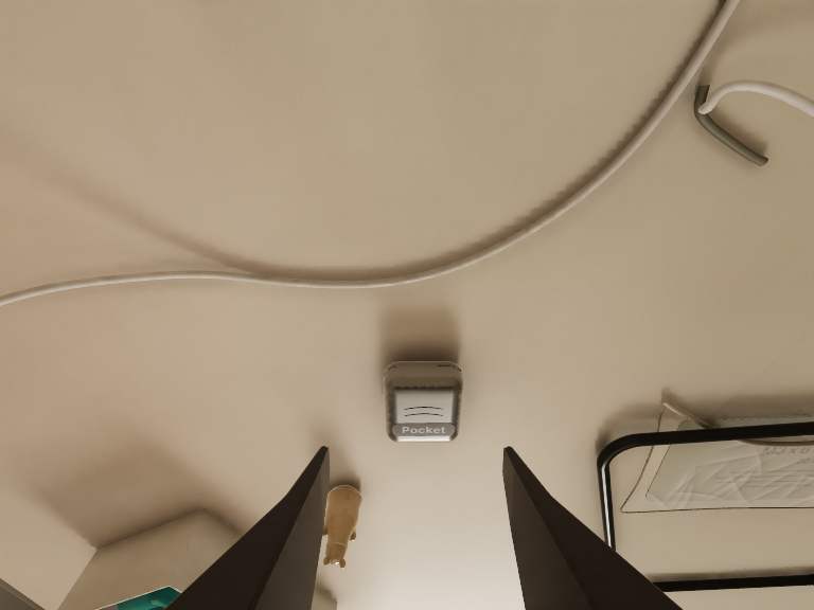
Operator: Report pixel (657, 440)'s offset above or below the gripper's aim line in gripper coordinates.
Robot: Down: 31 millimeters
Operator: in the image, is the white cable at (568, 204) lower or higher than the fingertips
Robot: Higher
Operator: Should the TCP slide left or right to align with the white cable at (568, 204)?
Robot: Right
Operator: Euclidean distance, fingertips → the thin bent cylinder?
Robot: ~172 millimeters
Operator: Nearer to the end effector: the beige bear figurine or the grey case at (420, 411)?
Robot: The grey case
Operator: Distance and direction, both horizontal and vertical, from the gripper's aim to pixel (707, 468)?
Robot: Right: 190 millimeters / down: 65 millimeters
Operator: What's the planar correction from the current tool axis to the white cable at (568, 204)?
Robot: Right: 62 millimeters / up: 96 millimeters
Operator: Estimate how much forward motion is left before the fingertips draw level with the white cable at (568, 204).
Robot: ~29 millimeters
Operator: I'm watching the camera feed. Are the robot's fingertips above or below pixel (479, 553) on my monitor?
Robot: Above
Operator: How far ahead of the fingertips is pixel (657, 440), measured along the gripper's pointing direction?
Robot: ~67 millimeters
